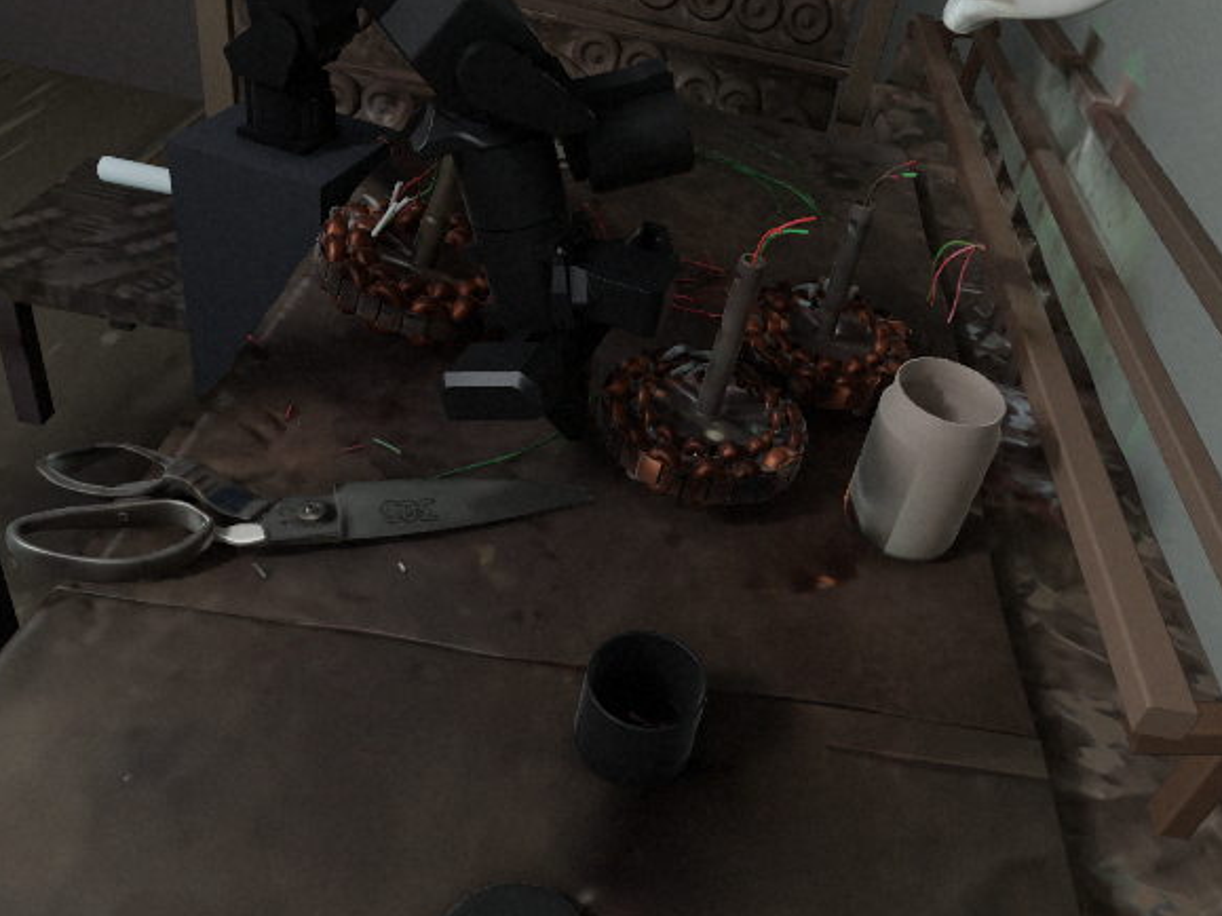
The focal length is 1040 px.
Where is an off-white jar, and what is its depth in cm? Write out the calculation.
Position in the image: (906, 473)
Endpoints: (890, 554), (960, 365)
Span in pixels = sqrt((960 - 890)^2 + (554 - 365)^2) = 202 px
Physical span ≈ 12.7 cm
Distance = focal length * physical span / span in pixels = 1040 * 12.7 / 202 = 65.4 cm
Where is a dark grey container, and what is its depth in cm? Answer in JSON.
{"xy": [657, 678], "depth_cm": 52.8}
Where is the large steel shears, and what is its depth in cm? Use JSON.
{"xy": [393, 513], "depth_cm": 58.7}
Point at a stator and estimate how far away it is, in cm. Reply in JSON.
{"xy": [697, 425], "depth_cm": 65.8}
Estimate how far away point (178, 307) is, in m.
1.592
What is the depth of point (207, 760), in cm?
45.5
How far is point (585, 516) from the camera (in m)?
0.632
